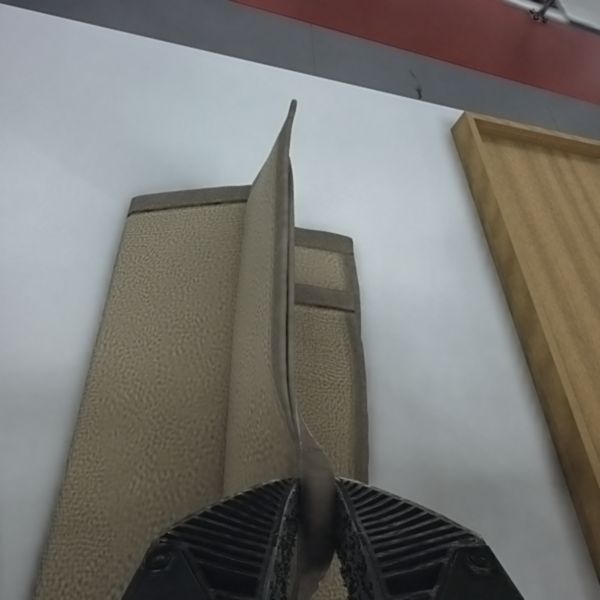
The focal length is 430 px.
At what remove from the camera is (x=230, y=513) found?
0.351ft

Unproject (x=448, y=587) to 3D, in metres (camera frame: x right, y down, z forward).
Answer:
(0.027, 0.052, 0.078)

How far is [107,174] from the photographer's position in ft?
1.02

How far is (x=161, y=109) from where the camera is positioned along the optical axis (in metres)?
0.35

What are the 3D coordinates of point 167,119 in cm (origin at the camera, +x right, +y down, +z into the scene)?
(-10.7, -14.6, 35.1)

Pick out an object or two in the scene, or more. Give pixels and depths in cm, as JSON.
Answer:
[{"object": "wooden tray wall", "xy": [485, 180], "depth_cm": 41.0}]

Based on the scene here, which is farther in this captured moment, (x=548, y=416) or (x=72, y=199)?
(x=548, y=416)

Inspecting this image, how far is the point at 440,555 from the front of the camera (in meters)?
0.09

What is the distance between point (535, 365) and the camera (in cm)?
34.5

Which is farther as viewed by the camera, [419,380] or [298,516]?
[419,380]

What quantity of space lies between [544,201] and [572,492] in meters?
0.28

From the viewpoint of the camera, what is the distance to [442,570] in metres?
0.08

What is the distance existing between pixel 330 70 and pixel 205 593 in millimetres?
1990

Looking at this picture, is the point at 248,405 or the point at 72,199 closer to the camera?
the point at 248,405

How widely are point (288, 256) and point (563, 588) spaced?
0.934ft

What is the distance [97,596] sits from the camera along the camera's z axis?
18.9 cm

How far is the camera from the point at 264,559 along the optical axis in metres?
0.09

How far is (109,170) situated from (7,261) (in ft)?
0.31
